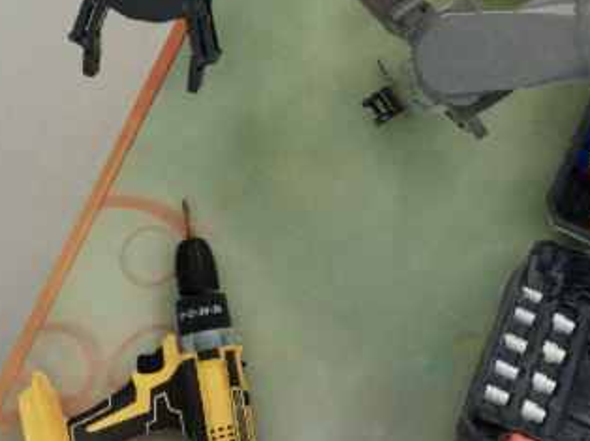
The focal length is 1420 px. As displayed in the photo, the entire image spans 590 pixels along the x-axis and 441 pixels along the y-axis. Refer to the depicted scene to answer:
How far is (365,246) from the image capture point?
1267 mm

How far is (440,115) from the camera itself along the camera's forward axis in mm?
1289

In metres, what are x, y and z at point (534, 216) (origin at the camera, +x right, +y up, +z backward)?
(0.215, 0.003, -1.264)

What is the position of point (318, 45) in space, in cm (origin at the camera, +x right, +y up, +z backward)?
(2.2, 16.1, -130.9)

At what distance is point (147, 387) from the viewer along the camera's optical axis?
3.965 feet

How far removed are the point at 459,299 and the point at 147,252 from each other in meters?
0.281

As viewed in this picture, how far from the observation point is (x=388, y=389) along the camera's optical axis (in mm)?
1239

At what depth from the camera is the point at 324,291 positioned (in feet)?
4.136

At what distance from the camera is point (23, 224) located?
2.065m

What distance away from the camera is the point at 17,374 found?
126.1 centimetres

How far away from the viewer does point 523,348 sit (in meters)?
1.125

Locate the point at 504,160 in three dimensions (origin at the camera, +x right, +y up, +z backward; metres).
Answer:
(0.190, 0.054, -1.276)

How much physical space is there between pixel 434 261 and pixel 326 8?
25.9cm

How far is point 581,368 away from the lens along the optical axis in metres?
1.139
